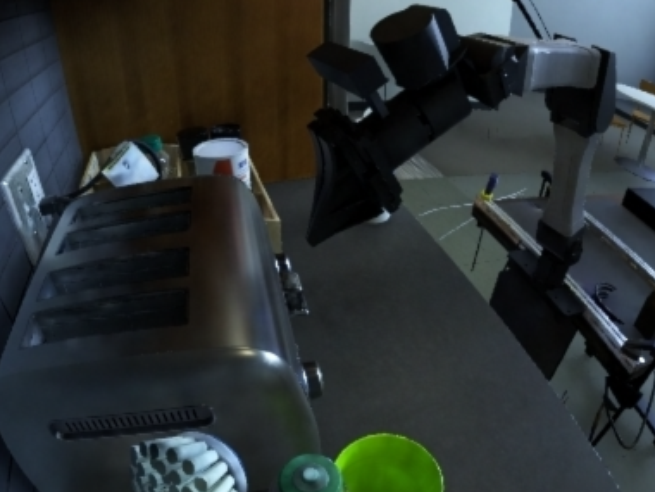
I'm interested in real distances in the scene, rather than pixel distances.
the point at (552,80) to the point at (602,353) straight line:
49 centimetres
viewer distance to the socket seen at (26,216):
43 centimetres
distance from camera to the point at (485,485):
39 centimetres
